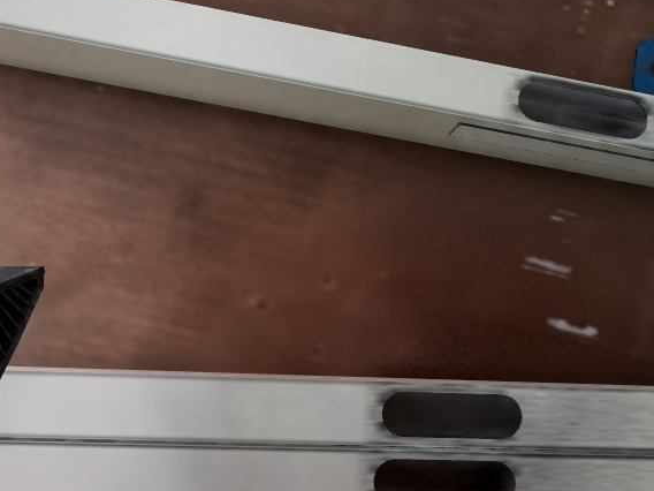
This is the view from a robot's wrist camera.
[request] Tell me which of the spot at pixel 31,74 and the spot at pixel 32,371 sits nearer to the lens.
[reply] spot at pixel 32,371
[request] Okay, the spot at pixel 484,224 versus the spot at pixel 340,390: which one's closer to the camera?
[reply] spot at pixel 340,390
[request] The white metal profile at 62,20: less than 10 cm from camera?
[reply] no
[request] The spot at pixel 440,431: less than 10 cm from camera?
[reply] no
